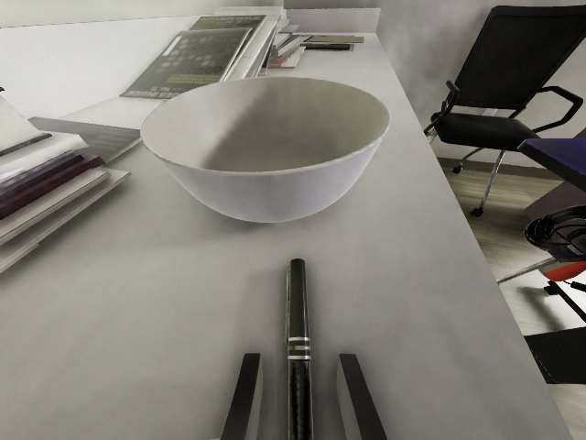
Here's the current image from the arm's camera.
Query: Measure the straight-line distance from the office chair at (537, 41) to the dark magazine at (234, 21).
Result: 1.556 meters
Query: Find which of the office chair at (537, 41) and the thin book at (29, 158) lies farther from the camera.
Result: the office chair
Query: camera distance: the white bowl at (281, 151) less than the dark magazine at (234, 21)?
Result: yep
